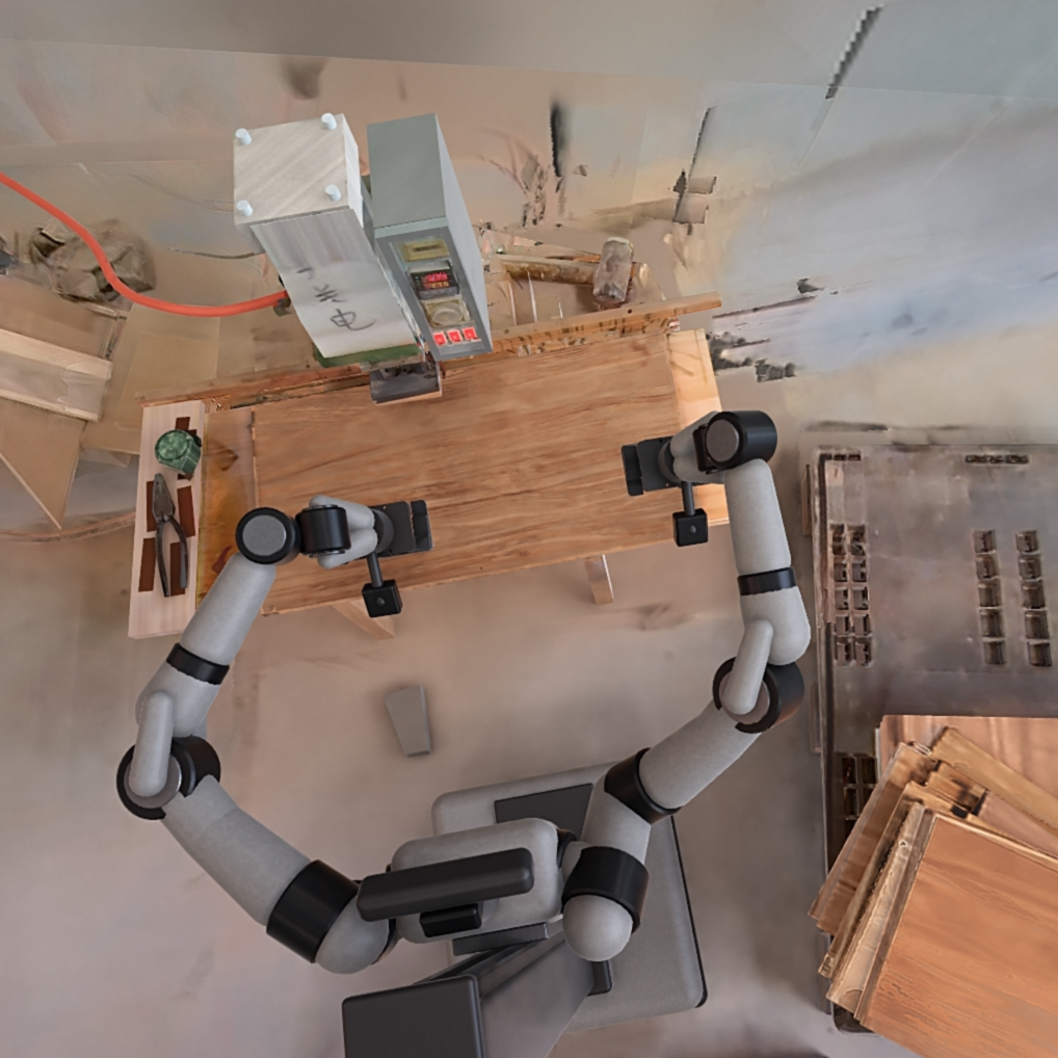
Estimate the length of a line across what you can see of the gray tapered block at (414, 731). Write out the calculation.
True size ~ 15.3 cm
Opposite edges: (402, 690), (422, 755)
Apparent size = sqrt((422 - 402)**2 + (755 - 690)**2) = 68 px
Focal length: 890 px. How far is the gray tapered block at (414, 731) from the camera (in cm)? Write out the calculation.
Distance from the camera = focal length * true size / apparent size = 890 * 15.3 / 68 = 200.2 cm
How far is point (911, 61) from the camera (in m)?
2.496
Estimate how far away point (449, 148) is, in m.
2.526
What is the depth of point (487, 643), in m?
2.066
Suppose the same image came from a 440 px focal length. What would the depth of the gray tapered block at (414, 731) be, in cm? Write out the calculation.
Distance from the camera = focal length * true size / apparent size = 440 * 15.3 / 68 = 99.0 cm
